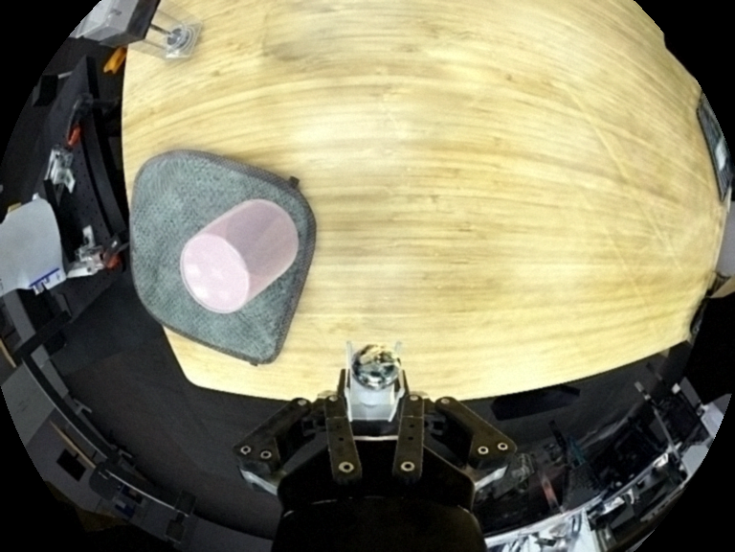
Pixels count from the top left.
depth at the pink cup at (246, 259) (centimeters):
14.5
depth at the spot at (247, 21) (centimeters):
14.1
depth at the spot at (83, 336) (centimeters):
40.7
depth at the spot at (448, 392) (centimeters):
30.1
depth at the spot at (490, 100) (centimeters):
17.1
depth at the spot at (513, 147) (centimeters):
18.7
